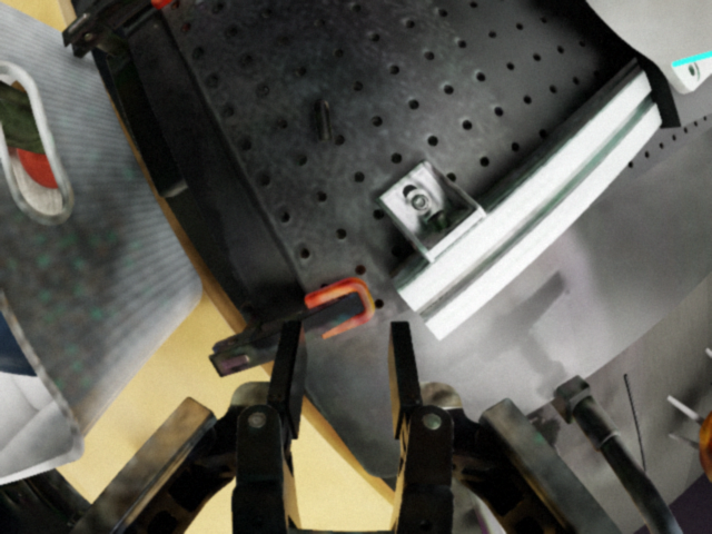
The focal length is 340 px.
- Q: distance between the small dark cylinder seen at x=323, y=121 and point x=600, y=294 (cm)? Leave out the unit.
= 25.4
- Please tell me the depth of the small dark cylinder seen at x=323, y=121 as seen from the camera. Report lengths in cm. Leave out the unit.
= 17.9
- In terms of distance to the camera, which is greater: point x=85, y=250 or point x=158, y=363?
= point x=158, y=363
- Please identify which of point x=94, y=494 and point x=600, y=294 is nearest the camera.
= point x=600, y=294
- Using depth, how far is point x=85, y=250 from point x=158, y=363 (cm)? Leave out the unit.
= 16.2
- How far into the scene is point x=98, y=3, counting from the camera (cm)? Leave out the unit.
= 12.9
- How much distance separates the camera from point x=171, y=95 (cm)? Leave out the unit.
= 19.0
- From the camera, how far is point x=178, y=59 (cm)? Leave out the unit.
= 18.4
